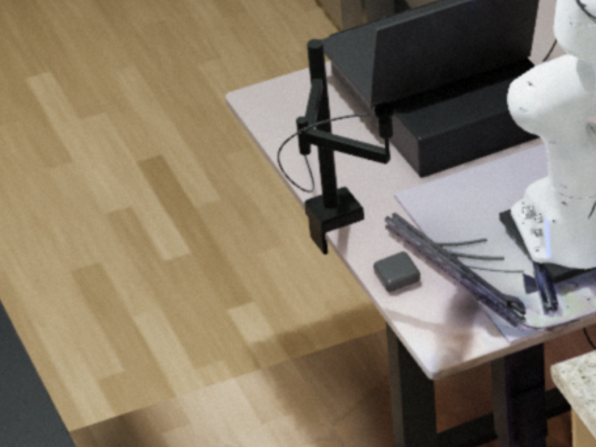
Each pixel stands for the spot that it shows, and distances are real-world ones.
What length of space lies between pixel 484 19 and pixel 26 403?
1066 mm

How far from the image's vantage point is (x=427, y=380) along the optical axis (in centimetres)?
535.9

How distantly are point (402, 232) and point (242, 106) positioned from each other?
531mm

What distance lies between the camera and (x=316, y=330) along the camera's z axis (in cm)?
597.2

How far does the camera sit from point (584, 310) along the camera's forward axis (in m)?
4.683

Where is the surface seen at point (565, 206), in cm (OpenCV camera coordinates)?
(44.8, -2.9, 465.9)

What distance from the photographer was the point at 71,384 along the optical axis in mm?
5901

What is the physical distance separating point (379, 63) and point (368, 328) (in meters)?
1.139

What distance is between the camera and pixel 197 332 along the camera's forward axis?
600.2 centimetres

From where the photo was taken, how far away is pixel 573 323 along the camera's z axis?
15.329 ft

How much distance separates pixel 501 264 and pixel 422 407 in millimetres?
672

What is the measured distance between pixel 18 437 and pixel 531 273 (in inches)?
35.89

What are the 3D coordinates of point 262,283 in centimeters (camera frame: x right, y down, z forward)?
(-7.7, 13.2, 611.3)

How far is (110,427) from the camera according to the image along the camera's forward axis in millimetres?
5783

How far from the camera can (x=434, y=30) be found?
4.943m

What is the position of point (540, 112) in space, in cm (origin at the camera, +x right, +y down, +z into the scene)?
(39.1, -18.0, 448.5)

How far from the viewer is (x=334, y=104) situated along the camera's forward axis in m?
5.212
